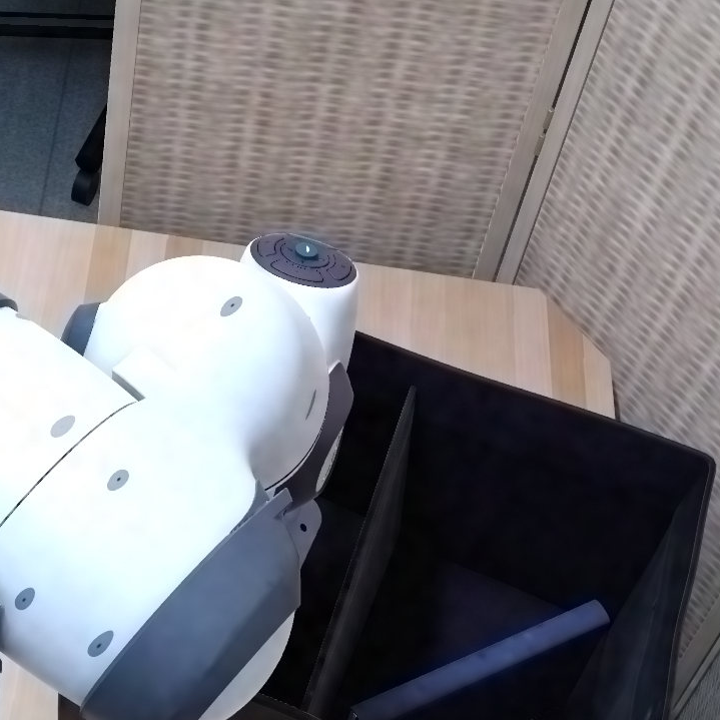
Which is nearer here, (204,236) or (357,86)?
(357,86)

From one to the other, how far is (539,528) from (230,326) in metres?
0.704

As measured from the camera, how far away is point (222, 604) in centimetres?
64.3

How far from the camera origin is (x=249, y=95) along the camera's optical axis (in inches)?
61.28

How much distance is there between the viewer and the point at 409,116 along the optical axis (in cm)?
157.6

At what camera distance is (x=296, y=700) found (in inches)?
51.99

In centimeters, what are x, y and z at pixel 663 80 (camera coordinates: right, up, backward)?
(25.0, 23.0, -144.9)

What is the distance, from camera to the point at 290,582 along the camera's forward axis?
67.4cm

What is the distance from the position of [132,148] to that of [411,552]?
458 millimetres

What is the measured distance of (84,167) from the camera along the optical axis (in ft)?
8.905

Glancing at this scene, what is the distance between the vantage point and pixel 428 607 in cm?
141.0

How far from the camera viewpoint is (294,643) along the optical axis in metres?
1.354

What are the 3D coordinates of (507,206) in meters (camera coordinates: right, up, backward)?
(0.139, 0.144, -1.657)

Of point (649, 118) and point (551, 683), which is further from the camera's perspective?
point (649, 118)

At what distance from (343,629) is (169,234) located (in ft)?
1.843

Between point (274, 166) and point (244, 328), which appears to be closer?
point (244, 328)

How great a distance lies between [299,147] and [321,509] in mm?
354
